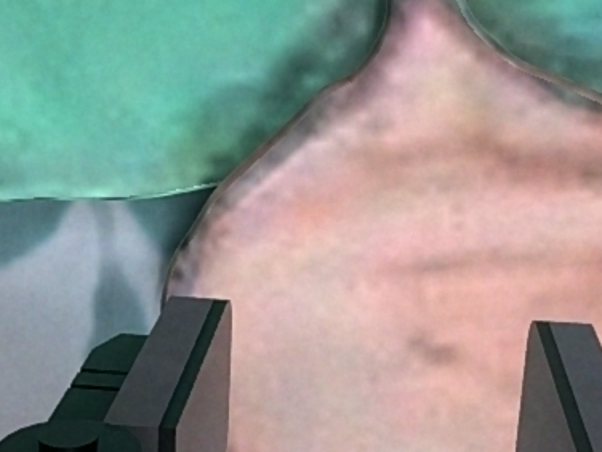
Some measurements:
dist the spot at pixel (543,310) to the spot at pixel (93,88) (centimetres) ... 9
the spot at pixel (431,40) distance to camera (centimetres) ... 22
lens-to-spot at pixel (260,230) distance (centimetres) ... 23
the spot at pixel (261,247) z distance from camera (centimetres) ... 23
the spot at pixel (543,310) depth (from camera) (centimetres) ... 24
depth at the spot at pixel (570,210) (centimetres) ... 23
